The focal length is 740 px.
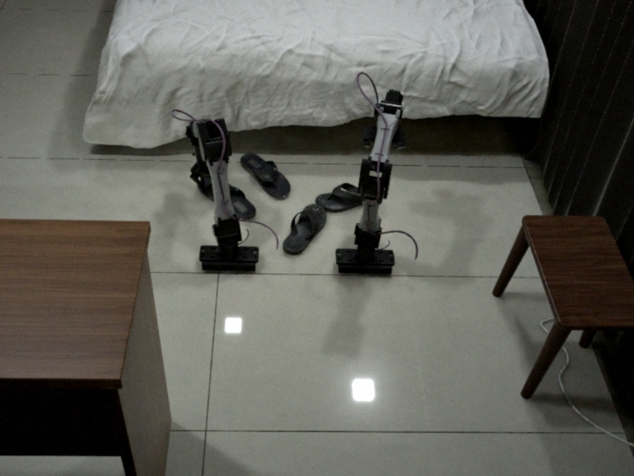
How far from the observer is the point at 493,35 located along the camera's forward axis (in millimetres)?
2797

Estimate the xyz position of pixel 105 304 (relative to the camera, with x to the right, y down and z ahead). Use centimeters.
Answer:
(-40.6, 12.7, 141.6)

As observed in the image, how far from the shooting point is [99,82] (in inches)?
107.93

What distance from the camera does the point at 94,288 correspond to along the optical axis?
1443 mm

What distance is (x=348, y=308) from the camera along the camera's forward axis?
2432 millimetres

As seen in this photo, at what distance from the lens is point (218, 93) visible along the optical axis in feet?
8.997

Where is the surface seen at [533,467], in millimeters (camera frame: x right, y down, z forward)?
(593, 629, 2060)

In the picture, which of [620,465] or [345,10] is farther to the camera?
[345,10]

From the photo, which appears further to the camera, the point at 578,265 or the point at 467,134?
the point at 467,134

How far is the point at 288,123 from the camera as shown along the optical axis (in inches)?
110.99

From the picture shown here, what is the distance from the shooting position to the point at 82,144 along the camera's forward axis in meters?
2.970

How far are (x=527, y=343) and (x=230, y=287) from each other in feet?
3.192

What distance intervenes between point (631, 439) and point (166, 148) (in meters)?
1.958

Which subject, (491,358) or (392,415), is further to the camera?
(491,358)

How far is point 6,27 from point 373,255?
230.1cm

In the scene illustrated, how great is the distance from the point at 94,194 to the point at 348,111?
1.000m

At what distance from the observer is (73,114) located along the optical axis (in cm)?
311.1
